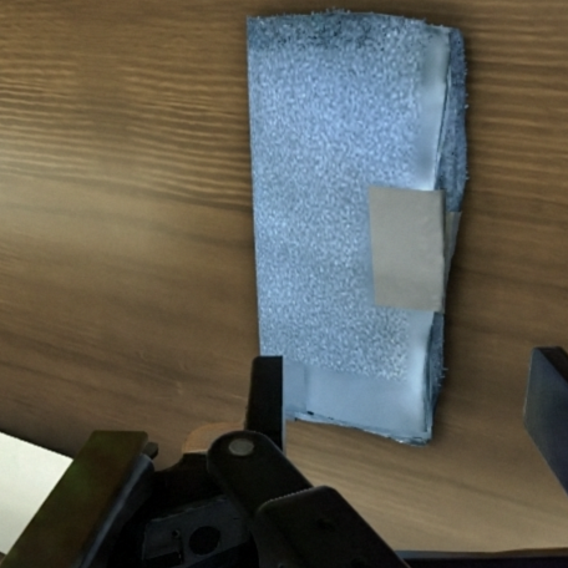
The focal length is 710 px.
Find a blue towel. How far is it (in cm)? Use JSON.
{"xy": [373, 126], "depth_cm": 25.3}
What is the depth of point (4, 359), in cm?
42.5
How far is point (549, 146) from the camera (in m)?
0.245
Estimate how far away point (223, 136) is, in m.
0.299
